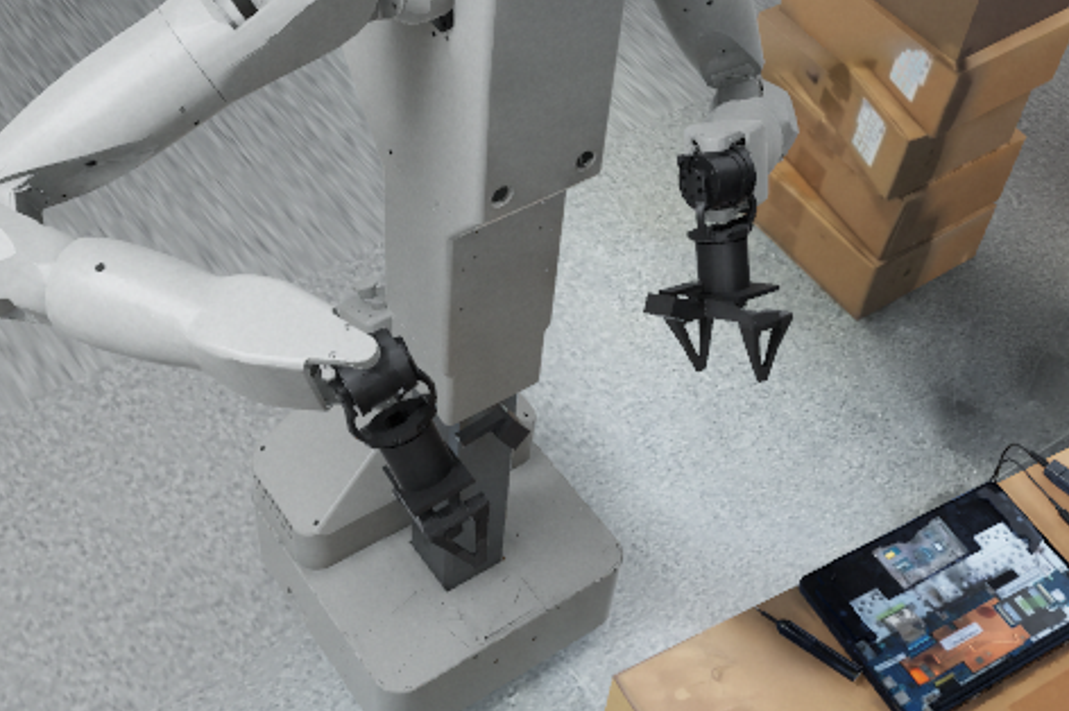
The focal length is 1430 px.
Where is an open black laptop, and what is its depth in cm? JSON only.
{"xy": [911, 612], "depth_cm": 156.1}
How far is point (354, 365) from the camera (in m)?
1.265
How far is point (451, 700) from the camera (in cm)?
246.2
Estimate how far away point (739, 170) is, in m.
1.526
